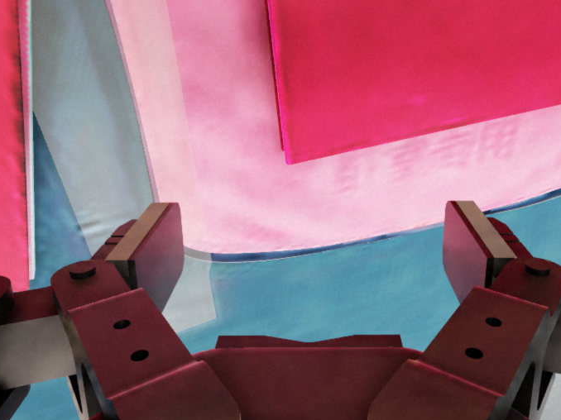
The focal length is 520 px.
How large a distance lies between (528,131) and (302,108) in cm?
13.4

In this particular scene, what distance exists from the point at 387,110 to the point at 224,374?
16.3 cm

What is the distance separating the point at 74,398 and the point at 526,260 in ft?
0.308

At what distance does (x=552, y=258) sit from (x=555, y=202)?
6.8 cm

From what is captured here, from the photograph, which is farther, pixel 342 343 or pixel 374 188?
pixel 374 188

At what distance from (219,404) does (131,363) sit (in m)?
0.018

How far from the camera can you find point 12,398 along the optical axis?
0.363 ft

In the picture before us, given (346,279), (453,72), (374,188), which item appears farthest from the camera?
(346,279)

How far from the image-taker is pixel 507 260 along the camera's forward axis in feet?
0.368

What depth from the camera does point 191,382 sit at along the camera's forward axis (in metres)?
0.069

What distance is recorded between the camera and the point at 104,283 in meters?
0.108

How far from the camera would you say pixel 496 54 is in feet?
0.697

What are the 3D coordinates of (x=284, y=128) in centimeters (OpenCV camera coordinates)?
(0.2, -3.4, 21.6)

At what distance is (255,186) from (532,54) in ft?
0.455

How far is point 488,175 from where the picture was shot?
0.279m

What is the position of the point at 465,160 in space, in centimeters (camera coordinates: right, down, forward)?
(9.8, -2.6, 26.9)

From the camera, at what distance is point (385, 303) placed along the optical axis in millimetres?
365

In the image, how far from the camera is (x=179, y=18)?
183 mm

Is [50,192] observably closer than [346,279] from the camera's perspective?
Yes

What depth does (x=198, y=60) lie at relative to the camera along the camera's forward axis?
7.75 inches

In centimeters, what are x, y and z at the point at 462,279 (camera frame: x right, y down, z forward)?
(4.7, 1.7, 13.2)

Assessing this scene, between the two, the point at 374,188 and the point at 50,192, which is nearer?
the point at 50,192

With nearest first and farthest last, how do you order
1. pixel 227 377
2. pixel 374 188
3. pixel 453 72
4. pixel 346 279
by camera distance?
1. pixel 227 377
2. pixel 453 72
3. pixel 374 188
4. pixel 346 279
